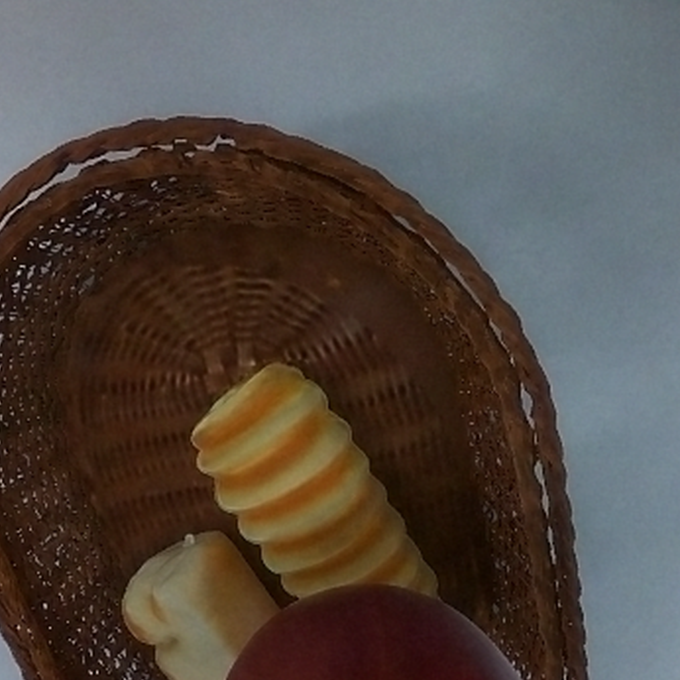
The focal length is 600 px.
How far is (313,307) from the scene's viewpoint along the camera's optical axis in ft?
0.880

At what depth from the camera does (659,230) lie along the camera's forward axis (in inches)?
9.94

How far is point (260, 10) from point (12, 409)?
19.8 cm

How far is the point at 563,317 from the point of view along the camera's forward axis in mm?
265

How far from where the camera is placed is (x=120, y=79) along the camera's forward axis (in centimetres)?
25.6

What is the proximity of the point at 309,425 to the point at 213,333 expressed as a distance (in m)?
0.068

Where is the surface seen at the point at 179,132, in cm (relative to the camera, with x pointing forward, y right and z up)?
(19.1, -5.0, 6.3)

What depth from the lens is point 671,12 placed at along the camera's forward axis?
234 millimetres

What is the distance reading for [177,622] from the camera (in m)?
0.254

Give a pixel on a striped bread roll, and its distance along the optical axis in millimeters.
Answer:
(315, 517), 242 millimeters

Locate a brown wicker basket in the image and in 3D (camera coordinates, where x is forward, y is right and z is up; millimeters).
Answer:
(116, 376), at (284, -108, -19)

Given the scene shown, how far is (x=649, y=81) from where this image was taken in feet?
0.787

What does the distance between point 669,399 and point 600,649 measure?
0.141 metres

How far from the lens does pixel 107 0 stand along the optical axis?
249 millimetres

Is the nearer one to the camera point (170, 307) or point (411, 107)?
point (411, 107)

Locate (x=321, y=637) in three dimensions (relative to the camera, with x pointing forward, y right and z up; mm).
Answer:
(117, -4, -61)

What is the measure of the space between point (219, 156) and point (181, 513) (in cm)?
18.9

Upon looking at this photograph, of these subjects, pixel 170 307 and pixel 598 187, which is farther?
pixel 170 307
